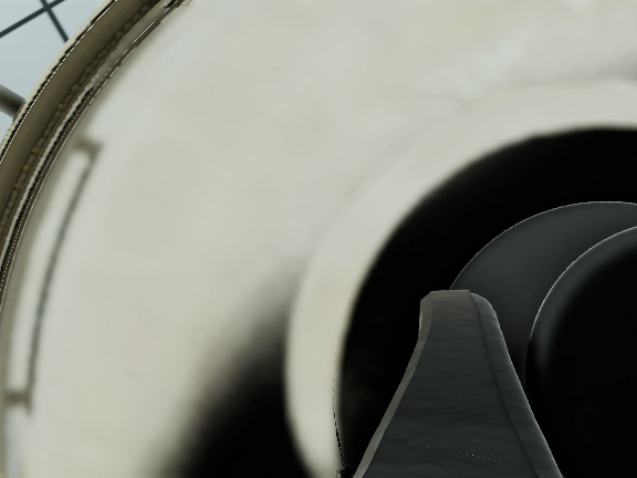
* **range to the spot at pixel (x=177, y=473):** 15 centimetres
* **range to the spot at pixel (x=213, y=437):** 15 centimetres
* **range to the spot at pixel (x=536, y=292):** 14 centimetres
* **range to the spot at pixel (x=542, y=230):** 14 centimetres
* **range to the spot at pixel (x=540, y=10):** 16 centimetres
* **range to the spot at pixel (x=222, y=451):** 14 centimetres
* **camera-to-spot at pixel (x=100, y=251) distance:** 16 centimetres
